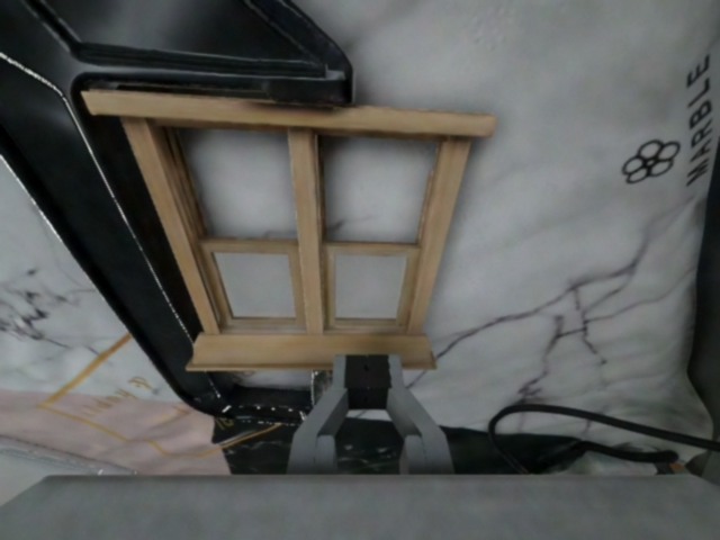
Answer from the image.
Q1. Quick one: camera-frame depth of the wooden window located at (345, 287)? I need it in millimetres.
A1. It's 148 millimetres away.

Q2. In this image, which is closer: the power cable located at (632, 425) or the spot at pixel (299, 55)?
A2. the spot at pixel (299, 55)

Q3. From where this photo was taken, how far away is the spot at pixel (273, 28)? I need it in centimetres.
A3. Close to 7.8 centimetres.

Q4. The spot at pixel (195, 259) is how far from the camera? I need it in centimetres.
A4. Somewhere near 12.7 centimetres.

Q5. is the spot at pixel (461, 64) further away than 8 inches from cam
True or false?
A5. false

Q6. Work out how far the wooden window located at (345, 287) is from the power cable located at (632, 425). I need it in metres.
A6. Estimated: 0.247 metres.

